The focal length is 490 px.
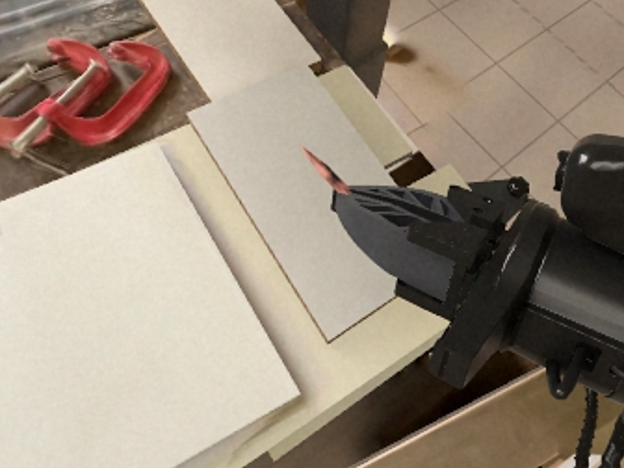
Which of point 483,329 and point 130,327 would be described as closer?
point 483,329

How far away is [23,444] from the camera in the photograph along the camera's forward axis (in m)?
0.363

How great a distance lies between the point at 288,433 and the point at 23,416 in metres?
0.169

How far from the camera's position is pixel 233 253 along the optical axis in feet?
1.394

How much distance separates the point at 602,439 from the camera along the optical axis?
1.242 ft

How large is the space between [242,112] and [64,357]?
231 mm

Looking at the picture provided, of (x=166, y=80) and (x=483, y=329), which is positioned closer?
(x=483, y=329)

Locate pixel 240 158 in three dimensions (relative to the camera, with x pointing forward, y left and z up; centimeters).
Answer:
(43.7, 5.7, 6.7)

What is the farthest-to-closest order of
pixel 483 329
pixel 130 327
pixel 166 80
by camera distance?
pixel 166 80
pixel 130 327
pixel 483 329

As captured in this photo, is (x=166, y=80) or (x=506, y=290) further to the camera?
(x=166, y=80)

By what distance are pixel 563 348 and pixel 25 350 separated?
0.351 m

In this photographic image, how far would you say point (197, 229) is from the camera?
0.415 metres

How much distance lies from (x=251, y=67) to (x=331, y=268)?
23.7 cm

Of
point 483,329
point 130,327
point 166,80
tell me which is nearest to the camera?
point 483,329

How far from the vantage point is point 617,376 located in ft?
0.583

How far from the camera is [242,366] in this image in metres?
0.378

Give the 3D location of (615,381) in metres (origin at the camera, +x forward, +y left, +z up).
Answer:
(0.181, -0.121, -0.059)

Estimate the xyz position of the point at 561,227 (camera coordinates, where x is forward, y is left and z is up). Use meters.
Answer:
(0.202, -0.112, 0.003)

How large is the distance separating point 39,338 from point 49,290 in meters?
0.034

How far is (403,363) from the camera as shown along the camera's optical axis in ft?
1.345

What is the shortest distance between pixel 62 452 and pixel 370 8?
2.058 ft

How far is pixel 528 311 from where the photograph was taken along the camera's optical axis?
0.192 meters

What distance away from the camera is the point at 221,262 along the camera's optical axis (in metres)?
0.406
